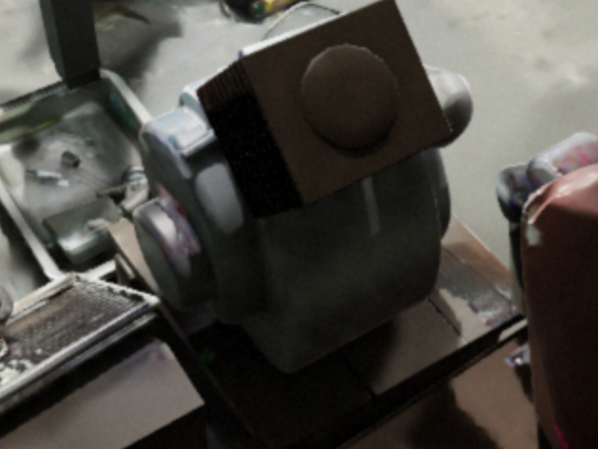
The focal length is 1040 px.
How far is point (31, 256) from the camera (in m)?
1.06
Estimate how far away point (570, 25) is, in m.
1.33
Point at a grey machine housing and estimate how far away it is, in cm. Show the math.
Pixel: (341, 220)
Opposite edges: (151, 274), (471, 98)
Span in pixels = sqrt((471 - 151)^2 + (274 - 98)^2) = 365 px
Physical span ≈ 28.2 cm
Depth = focal length * physical span / span in pixels = 1040 * 28.2 / 365 = 80.4 cm
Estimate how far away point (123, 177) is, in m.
1.08
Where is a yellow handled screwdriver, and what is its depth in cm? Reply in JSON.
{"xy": [267, 4], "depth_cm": 130.2}
